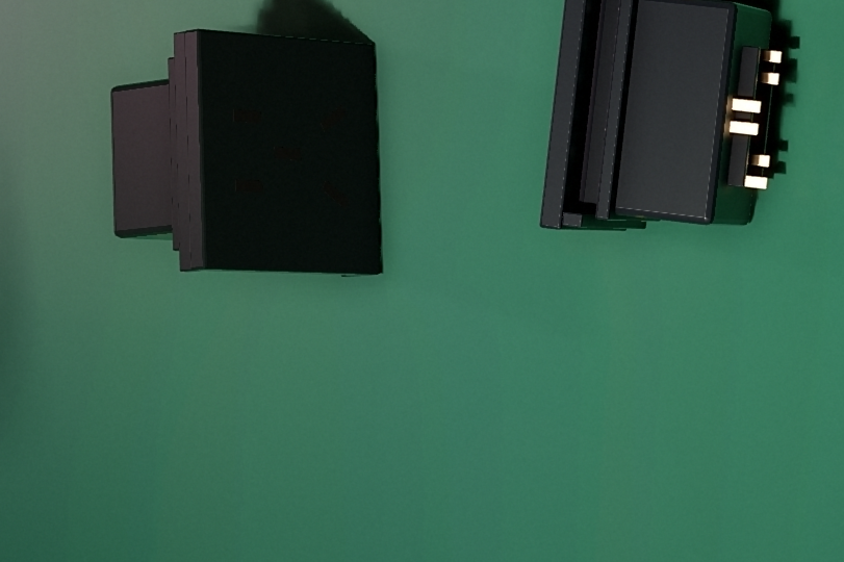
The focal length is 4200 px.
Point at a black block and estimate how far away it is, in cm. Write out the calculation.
Position in the image: (300, 144)
Edge pixels: (112, 152), (376, 152)
Apparent size = 376 - 112 = 264 px
Physical size ≈ 4.9 cm
Depth = focal length * physical size / apparent size = 4200 * 4.9 / 264 = 78.0 cm
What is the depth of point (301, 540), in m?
0.785
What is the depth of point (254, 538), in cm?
79.1
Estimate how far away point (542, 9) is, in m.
0.761
